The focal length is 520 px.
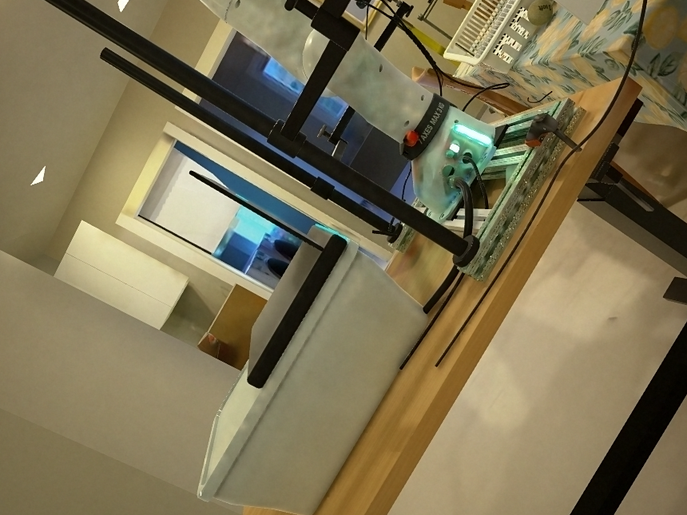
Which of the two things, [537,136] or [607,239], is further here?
[607,239]

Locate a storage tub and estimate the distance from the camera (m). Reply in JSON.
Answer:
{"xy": [299, 425], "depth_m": 0.886}

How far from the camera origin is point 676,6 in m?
0.974

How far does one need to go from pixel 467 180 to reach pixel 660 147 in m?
1.418

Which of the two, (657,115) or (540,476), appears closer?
(657,115)

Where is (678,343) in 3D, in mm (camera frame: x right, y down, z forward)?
(769, 198, 1185)

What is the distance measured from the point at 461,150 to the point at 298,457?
2.043 feet

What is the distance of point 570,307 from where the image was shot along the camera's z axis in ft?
6.411

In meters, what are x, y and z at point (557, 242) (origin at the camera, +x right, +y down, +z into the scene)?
(0.936, -0.066, 2.277)

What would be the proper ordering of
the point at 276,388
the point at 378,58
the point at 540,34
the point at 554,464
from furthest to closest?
the point at 554,464
the point at 540,34
the point at 378,58
the point at 276,388

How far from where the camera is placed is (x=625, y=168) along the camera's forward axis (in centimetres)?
210.6

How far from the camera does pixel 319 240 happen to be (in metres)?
0.958

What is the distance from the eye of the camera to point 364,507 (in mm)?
767

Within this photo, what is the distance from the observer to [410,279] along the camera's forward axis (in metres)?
1.124

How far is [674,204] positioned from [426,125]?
4.060 feet

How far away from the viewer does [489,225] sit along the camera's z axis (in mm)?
805

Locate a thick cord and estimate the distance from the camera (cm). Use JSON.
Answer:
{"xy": [467, 200], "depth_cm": 86.2}

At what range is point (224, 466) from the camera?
86.4 centimetres

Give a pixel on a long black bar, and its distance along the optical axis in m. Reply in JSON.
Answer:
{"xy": [300, 282], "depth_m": 0.888}

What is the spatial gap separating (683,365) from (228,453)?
0.988 meters
